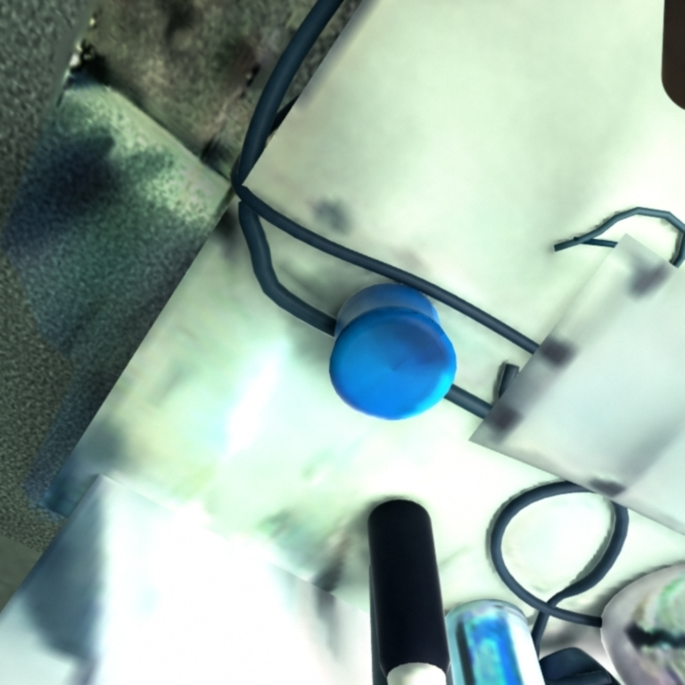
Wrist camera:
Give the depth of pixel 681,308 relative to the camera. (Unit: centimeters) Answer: 19.5
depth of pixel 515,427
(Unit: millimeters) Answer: 222
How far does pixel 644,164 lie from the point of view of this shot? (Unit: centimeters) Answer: 17.3
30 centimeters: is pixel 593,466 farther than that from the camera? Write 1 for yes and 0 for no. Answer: 0
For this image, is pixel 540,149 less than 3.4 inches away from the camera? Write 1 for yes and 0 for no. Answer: 0
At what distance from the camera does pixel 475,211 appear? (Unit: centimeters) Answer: 18.4
